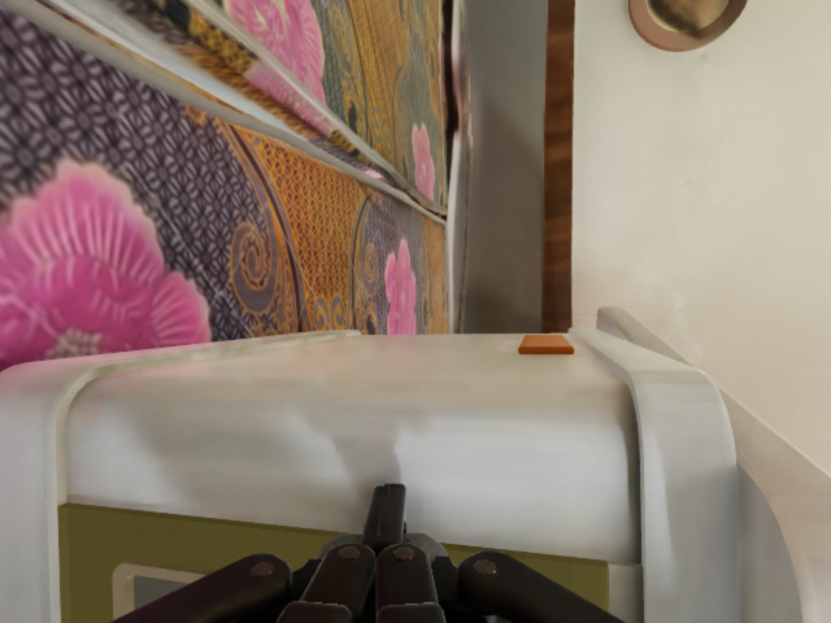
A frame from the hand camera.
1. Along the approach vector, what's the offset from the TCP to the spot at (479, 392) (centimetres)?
1.1 centimetres
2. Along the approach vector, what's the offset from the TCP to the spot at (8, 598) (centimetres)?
3.6 centimetres
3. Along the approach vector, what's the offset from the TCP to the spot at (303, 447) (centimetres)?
1.4 centimetres
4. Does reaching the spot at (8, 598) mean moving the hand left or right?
left
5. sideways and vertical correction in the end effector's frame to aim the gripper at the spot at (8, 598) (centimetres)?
left by 16.3 centimetres, down by 5.6 centimetres
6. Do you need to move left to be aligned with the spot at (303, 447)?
yes
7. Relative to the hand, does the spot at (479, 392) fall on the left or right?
right
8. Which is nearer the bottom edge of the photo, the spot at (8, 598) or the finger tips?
the spot at (8, 598)
